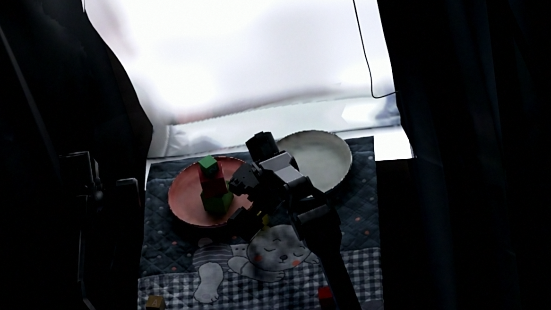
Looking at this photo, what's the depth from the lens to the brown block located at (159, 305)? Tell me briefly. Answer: I'd estimate 4.30 meters.
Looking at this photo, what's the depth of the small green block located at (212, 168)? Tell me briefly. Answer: I'd estimate 4.40 meters.
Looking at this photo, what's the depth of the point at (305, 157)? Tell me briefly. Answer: I'd estimate 4.54 meters.
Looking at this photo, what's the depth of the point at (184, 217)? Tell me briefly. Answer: I'd estimate 4.48 meters.
